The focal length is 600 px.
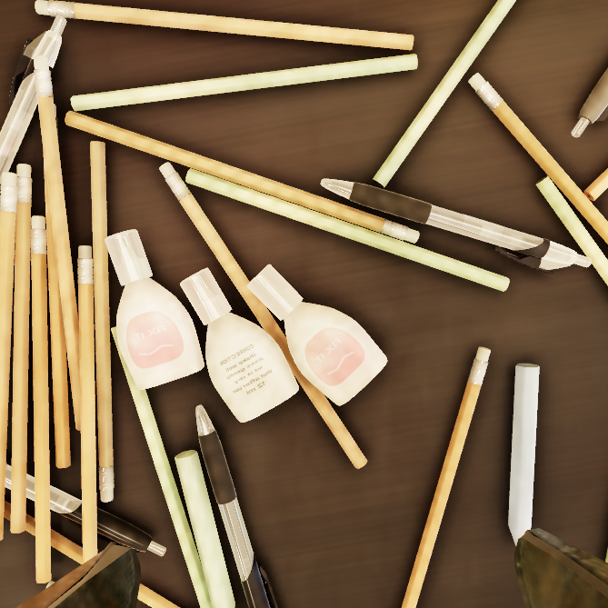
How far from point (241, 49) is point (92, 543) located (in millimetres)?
262

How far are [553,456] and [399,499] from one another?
0.087m

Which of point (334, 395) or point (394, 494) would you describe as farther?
point (394, 494)

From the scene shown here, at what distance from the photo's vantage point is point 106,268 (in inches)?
12.25

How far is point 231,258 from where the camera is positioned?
309 millimetres

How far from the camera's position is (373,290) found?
317 millimetres

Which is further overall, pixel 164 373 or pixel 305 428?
pixel 305 428

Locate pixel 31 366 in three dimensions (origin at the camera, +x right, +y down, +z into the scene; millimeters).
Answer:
(-144, 33, 321)

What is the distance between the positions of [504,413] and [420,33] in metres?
0.203

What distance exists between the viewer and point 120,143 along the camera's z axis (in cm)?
30.6

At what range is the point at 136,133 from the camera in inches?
12.19

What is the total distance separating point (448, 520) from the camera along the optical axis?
0.328m

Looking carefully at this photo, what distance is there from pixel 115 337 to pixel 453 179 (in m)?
0.192

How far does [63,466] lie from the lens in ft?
1.046

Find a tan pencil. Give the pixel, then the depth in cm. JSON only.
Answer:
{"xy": [54, 183], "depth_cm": 29.8}

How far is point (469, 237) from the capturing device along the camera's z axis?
314 mm

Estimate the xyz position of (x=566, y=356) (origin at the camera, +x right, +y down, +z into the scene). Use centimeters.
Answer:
(14.0, 2.8, 32.0)
